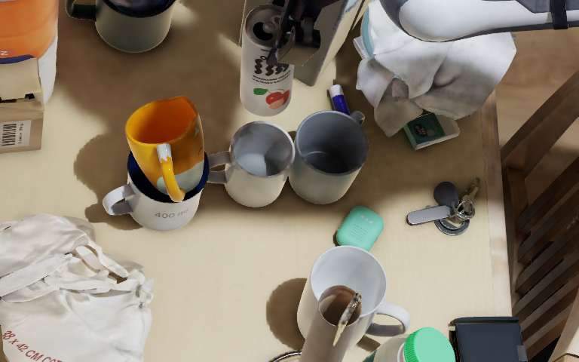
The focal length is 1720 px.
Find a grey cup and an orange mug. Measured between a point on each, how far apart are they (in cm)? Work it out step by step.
Grey cup: at (323, 179), depth ≈ 204.1 cm
Orange mug: at (160, 145), depth ≈ 192.0 cm
Offset across the image ≈ 18.7 cm
Depth offset = 204.1 − 192.0 = 12.1 cm
Straight-line distance = √(offset across the image² + depth offset²) = √(18.7² + 12.1²) = 22.3 cm
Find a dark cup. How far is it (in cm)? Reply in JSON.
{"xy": [150, 32], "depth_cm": 212.3}
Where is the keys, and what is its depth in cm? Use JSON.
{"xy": [449, 202], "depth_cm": 212.1}
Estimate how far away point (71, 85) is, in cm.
212.7
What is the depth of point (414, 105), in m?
2.108
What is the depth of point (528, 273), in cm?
229.8
